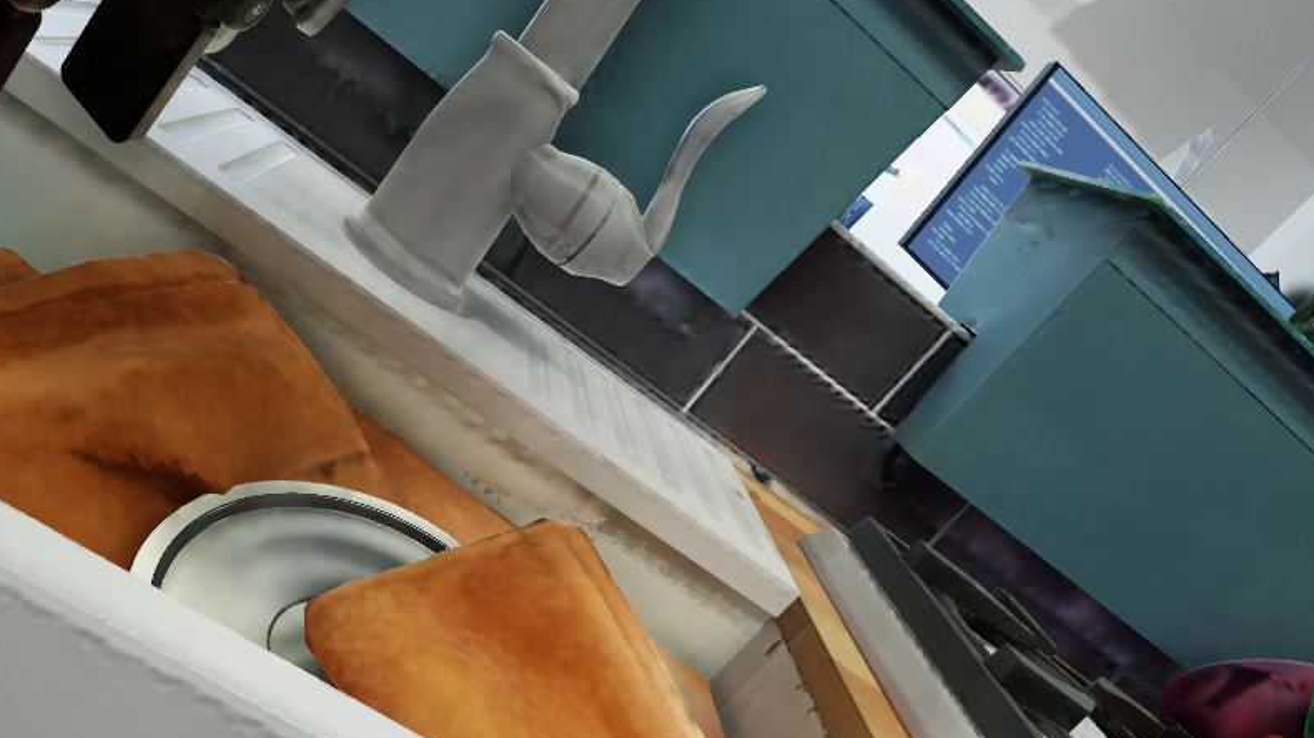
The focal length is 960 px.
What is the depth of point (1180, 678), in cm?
41.1
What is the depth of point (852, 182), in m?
0.33
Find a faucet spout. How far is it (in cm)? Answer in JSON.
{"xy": [574, 32], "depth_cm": 27.5}
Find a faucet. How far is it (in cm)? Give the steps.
Pixel: (443, 213)
Edges: (389, 279), (556, 75)
Span in the image = √((556 - 389)² + (279 - 75)²) = 264 px
True span ≈ 7.7 cm
Depth = focal length · true span / span in the image = 960 · 7.7 / 264 = 28.0 cm
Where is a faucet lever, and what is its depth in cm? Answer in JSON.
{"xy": [571, 213], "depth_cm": 29.1}
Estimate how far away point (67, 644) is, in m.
0.13
